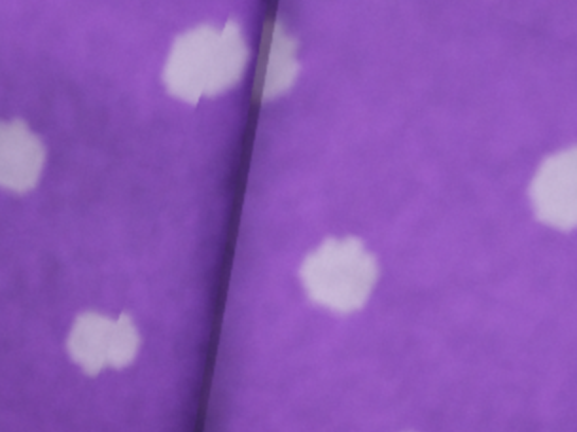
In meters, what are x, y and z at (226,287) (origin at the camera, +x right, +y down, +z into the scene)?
(-0.007, 0.008, 0.082)

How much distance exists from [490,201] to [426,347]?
0.02m

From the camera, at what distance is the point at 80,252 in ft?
0.28

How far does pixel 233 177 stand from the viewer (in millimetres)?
85

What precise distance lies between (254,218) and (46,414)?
39mm

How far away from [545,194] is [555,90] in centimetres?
1.1

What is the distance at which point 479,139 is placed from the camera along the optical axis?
0.08 m

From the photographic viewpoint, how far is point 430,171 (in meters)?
0.08

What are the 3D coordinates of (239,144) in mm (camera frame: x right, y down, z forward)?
(-6, -8, 84)

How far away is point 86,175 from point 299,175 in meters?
0.03

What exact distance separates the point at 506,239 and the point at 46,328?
5.5 cm

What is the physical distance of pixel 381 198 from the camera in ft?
0.27

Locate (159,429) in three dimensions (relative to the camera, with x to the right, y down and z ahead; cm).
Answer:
(-1.7, 2.8, 8.9)

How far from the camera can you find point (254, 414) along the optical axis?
0.08 metres

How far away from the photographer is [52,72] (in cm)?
8.3

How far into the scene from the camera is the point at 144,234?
8.5 cm

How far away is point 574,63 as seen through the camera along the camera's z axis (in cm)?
8.0

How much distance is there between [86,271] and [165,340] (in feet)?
0.04
